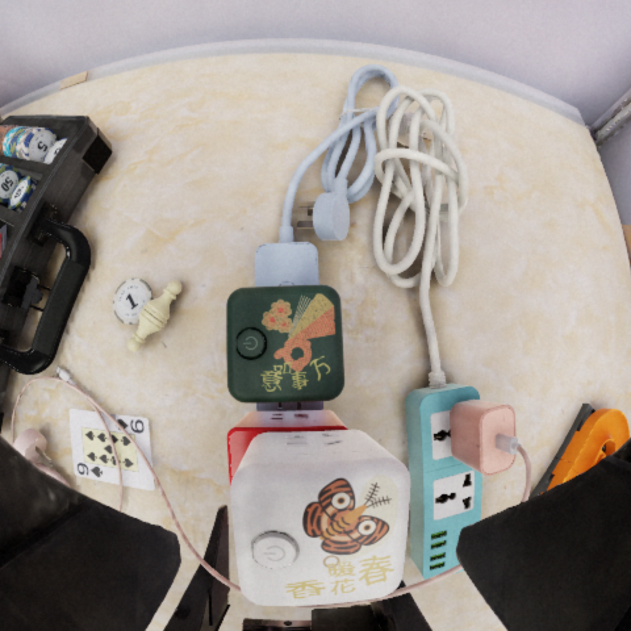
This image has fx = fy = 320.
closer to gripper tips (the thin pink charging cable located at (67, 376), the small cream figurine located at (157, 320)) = small cream figurine
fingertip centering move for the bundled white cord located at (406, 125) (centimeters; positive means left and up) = [-8, 23]
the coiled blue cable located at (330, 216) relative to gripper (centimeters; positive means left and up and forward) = [-1, 14, 13]
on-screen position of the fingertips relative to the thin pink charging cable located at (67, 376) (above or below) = below
